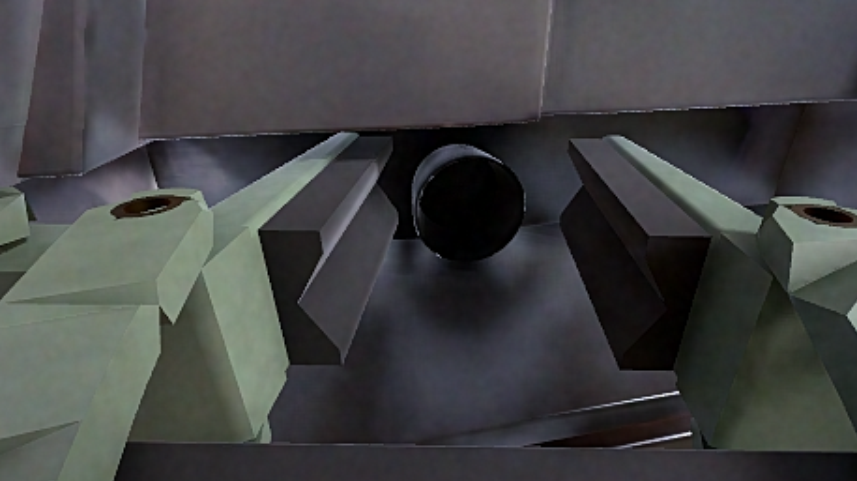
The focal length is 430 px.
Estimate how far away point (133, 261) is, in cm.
3.3
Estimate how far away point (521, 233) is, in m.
0.133
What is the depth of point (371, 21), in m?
0.065
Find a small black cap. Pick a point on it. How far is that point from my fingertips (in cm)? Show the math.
Where the fingertips would meet: at (479, 180), depth ~ 10.0 cm
Small black cap: at (476, 227), depth ~ 12.4 cm
Forward = object depth - fingertip depth = 12.4 - 10.0 = 2.4 cm
Right of the fingertips ~ -0.1 cm
Down from the fingertips ~ 1.0 cm
Total distance = sqrt(forward**2 + right**2 + down**2) = sqrt(2.4**2 + (-0.1)**2 + 1.0**2) = 2.6 cm
